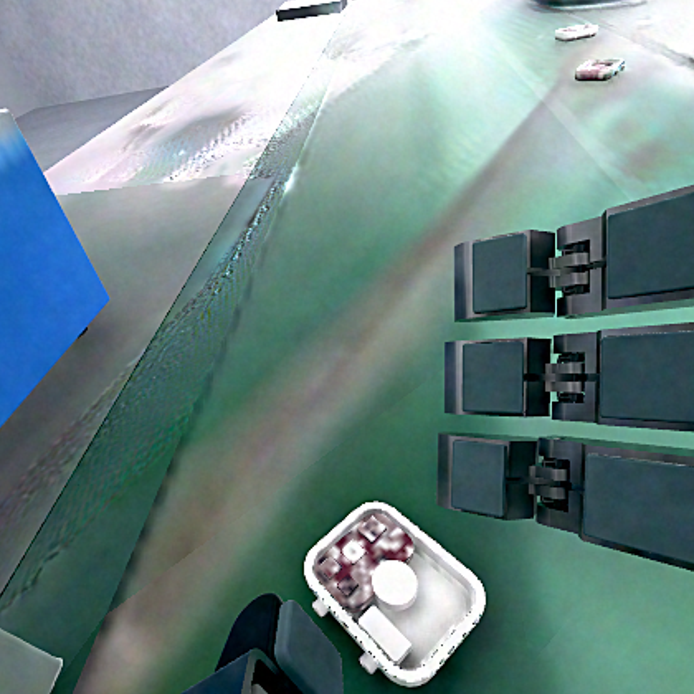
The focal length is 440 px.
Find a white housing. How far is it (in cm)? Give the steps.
Position in the image: (430, 605)
Edge pixels: (352, 636), (432, 539)
Span in the image = √((432 − 352)² + (636 − 539)²) = 126 px
Real span ≈ 4.1 cm
Depth = focal length × real span / span in the image = 440 × 4.1 / 126 = 14.3 cm
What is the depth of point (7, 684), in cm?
13.0
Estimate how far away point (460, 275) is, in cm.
14.4
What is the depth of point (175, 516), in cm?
19.0
